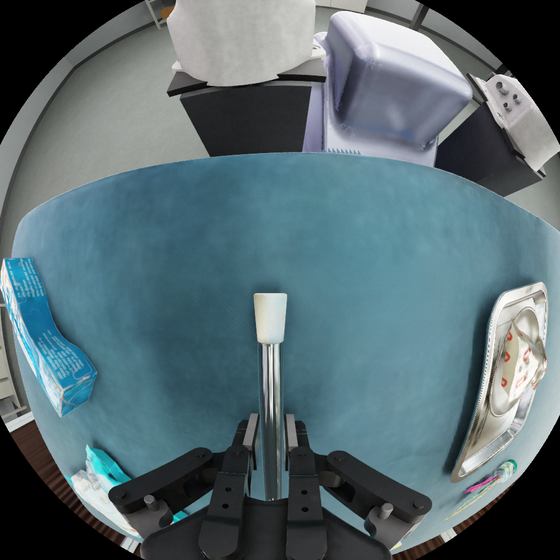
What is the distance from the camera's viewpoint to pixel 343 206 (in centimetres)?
14.4

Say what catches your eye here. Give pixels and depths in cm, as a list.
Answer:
- silver wrapper (513, 340): 11.0 cm
- blue box (62, 374): 10.1 cm
- stick (270, 470): 11.0 cm

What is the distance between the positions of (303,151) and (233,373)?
0.547 m

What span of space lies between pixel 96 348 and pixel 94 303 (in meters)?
0.043

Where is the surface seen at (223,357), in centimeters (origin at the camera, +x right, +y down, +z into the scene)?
(-4.0, 5.5, 14.0)

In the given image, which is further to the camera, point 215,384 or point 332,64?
point 332,64

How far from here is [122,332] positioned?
0.141 m

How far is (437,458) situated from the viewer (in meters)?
0.133

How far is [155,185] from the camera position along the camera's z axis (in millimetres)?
146

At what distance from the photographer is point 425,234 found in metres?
0.143

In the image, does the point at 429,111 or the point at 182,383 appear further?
the point at 429,111

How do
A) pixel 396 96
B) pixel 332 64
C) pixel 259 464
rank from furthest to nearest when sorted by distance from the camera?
pixel 332 64 > pixel 396 96 > pixel 259 464

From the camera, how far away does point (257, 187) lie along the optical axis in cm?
14.5

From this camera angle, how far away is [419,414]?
13.6cm

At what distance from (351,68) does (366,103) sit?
0.061 m

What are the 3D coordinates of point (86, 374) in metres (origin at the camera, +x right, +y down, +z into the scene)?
(-0.177, 0.086, 0.124)

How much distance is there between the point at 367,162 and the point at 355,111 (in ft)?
0.633

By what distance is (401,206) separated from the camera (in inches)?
5.67
